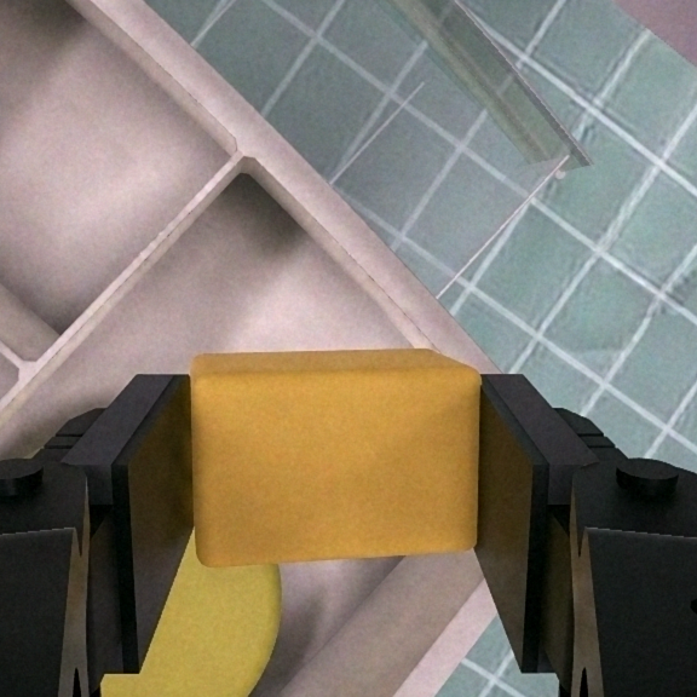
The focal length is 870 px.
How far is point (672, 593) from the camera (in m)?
0.046
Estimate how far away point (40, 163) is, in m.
0.172
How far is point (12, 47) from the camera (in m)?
0.169
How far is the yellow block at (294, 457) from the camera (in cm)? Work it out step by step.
Physical size ~ 3.5 cm
Edges: (192, 460), (478, 453)
Apparent size = sqrt((478 - 192)**2 + (460 - 453)**2) = 286 px
Depth = focal length * physical size / apparent size = 870 * 3.5 / 286 = 10.6 cm
